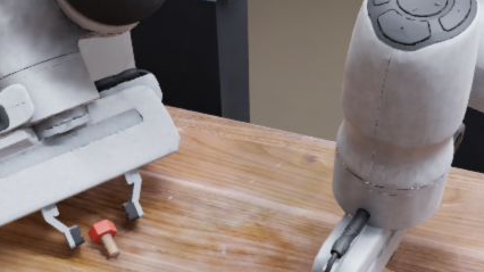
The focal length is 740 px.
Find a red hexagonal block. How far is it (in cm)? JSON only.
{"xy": [102, 236], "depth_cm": 71.6}
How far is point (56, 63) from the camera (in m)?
0.655
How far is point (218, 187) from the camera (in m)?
0.782
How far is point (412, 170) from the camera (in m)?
0.522
